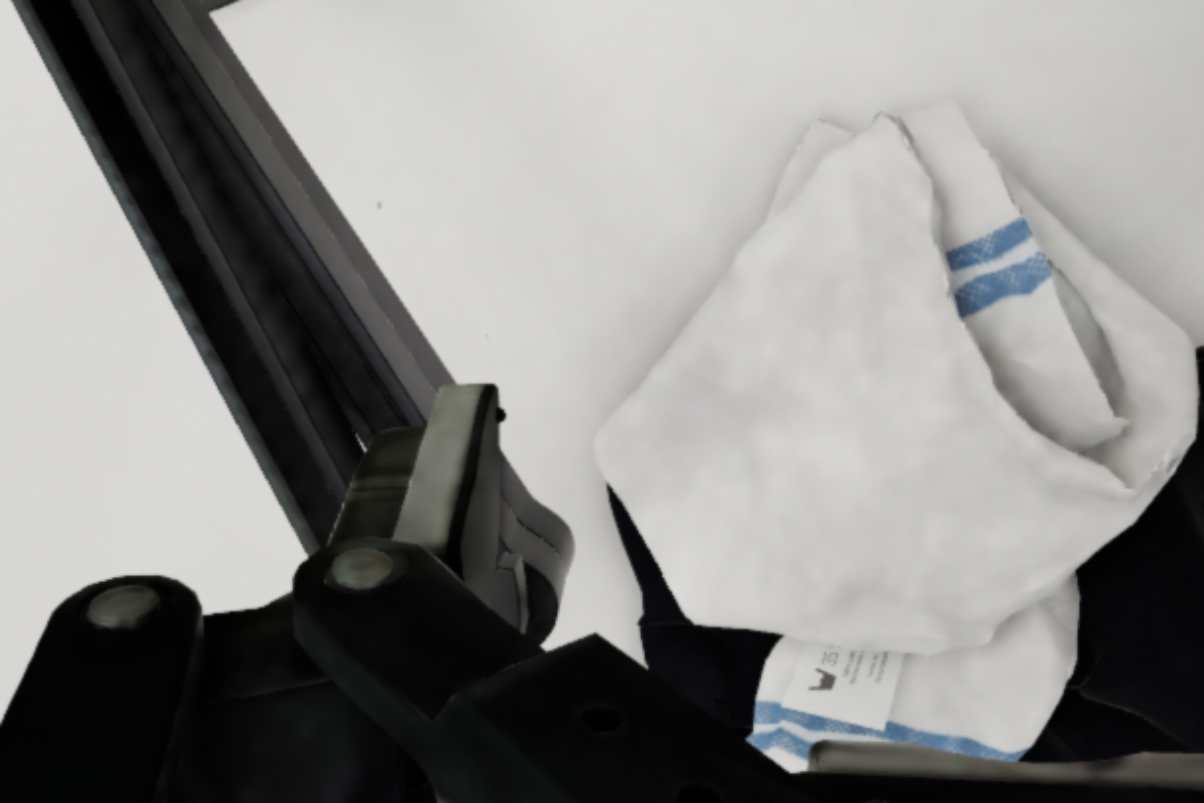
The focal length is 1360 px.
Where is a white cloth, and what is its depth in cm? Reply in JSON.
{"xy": [894, 436], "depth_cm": 47.5}
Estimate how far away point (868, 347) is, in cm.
48.5
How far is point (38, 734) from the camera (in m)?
0.09
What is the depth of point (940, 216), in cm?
47.6
